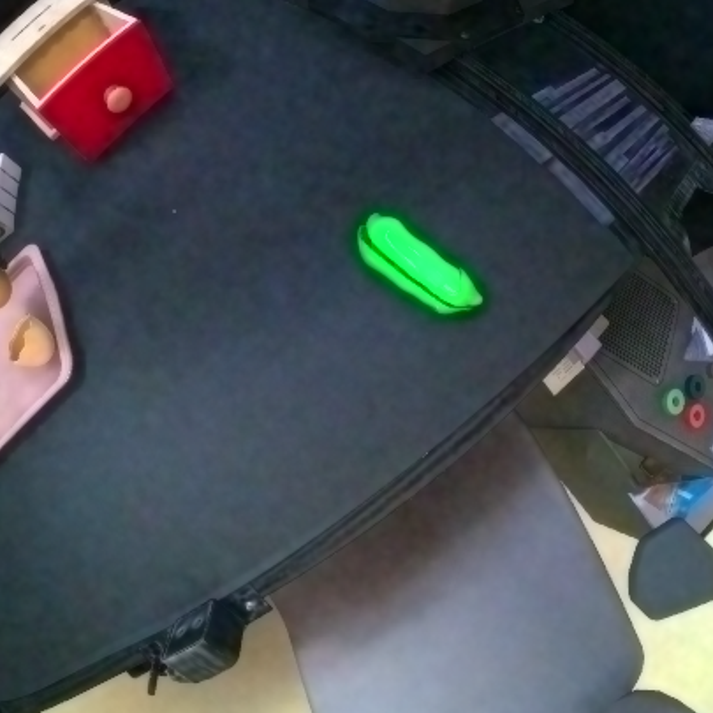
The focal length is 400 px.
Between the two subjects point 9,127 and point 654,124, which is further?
point 9,127

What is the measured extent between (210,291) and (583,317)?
0.260m

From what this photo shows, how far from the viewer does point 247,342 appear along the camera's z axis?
0.828 ft

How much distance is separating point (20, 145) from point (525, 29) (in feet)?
1.970

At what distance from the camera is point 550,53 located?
287 mm

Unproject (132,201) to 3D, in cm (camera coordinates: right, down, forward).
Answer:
(-18.7, -12.6, 27.7)

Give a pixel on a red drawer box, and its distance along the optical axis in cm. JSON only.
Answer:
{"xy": [48, 48], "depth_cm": 22.2}

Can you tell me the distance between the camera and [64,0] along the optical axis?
0.207m

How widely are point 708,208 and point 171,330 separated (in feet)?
1.920

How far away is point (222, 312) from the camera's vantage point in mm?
257

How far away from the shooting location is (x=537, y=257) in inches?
9.92

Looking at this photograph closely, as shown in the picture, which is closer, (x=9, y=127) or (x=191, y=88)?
(x=191, y=88)

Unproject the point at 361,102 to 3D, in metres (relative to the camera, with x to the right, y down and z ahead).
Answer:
(0.006, -0.207, 0.280)

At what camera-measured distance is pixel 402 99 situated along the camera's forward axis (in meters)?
0.279

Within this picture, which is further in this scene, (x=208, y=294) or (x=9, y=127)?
(x=9, y=127)

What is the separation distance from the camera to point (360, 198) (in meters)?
0.265

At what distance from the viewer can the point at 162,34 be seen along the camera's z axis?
31.8 centimetres

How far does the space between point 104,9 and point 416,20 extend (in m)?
0.290
